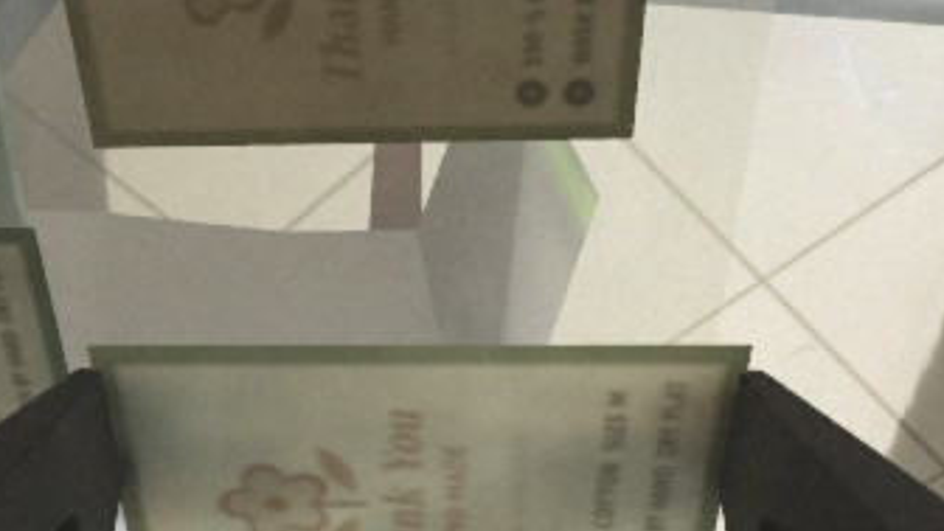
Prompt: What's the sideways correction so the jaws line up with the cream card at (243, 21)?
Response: 0.8 inches to the left, more or less.

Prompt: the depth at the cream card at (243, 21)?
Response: Looks like 4.8 inches.

